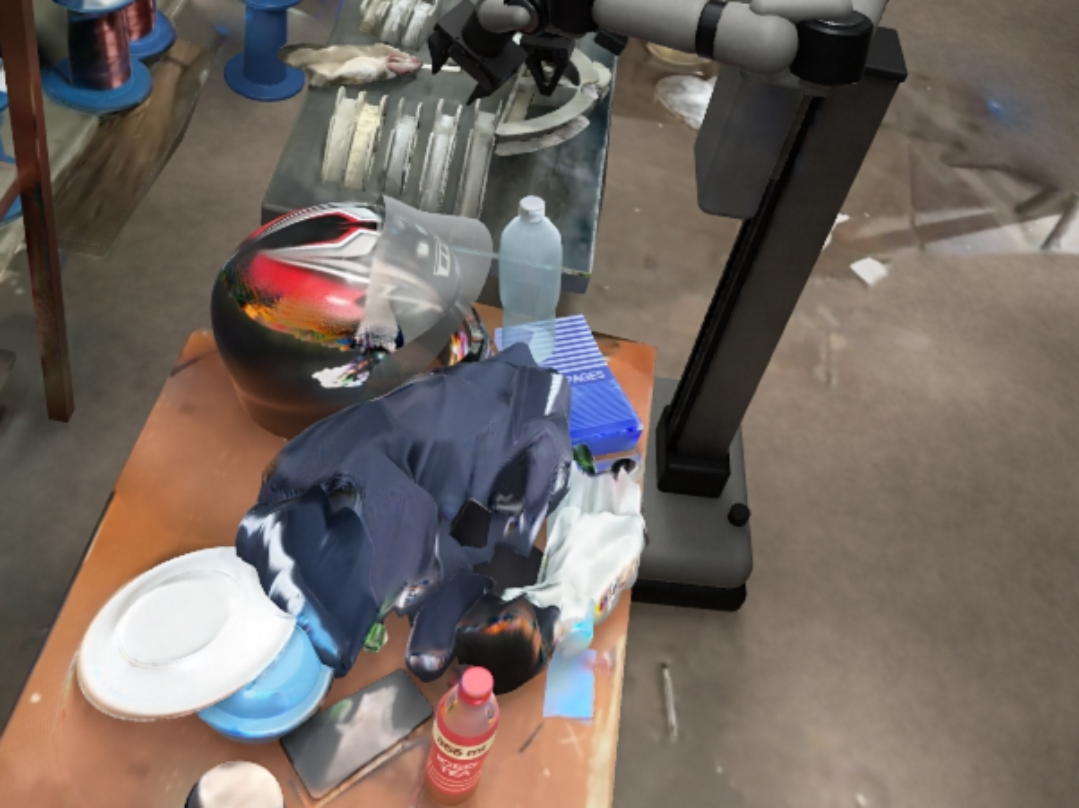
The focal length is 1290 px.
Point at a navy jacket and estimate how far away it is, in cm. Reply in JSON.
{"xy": [343, 531], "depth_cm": 144.6}
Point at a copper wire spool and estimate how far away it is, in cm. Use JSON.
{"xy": [112, 76], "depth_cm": 299.6}
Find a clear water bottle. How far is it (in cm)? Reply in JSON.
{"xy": [531, 325], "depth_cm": 174.0}
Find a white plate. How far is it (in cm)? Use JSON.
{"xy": [178, 633], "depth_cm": 137.0}
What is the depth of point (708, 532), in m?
2.47
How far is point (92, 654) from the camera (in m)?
1.38
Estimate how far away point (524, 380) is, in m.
1.60
